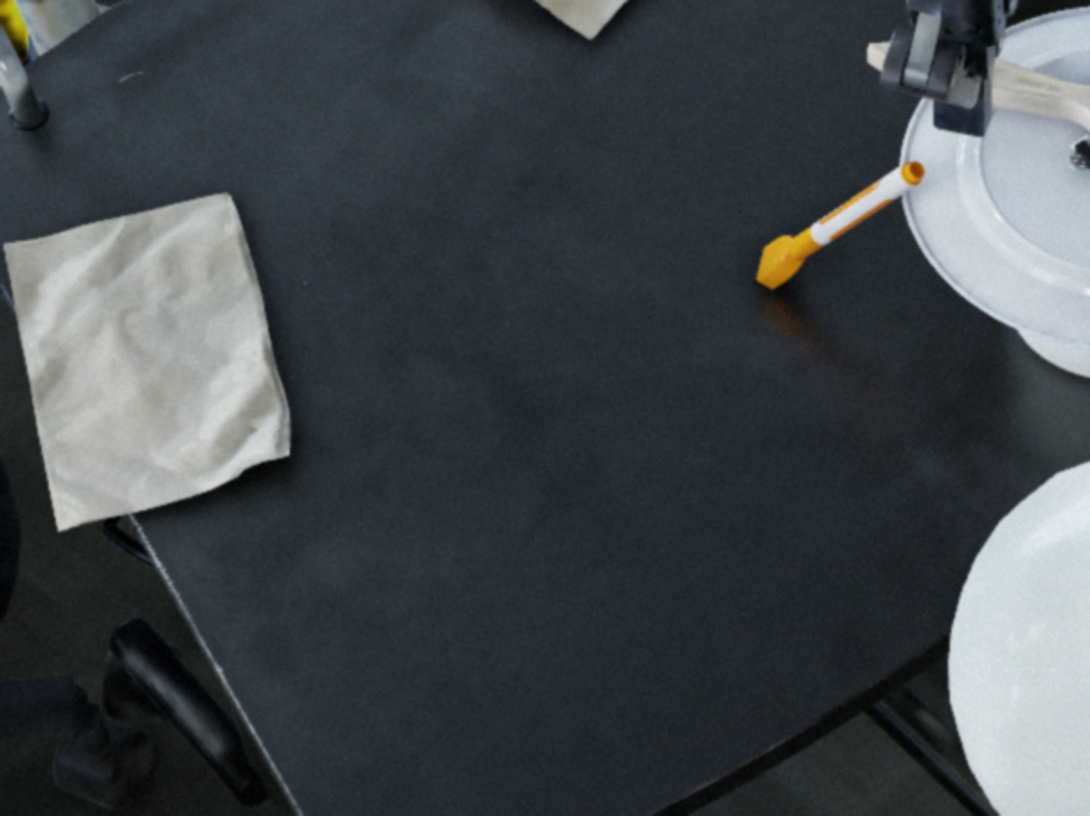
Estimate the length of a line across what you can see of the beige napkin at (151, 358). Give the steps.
Physical size ≈ 10.6 cm
Opposite edges: (30, 387), (267, 332)
Size in pixels = √((267 - 30)² + (387 - 332)²) = 243 px
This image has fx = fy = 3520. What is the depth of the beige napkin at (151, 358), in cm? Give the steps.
Distance from the camera = focal length · physical size / size in pixels = 3520 · 10.6 / 243 = 153.5 cm
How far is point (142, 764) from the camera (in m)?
2.211
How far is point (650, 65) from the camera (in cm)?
164.2
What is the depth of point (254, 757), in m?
2.097
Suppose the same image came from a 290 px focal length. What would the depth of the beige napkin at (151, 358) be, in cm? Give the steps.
Distance from the camera = focal length · physical size / size in pixels = 290 · 10.6 / 243 = 12.7 cm
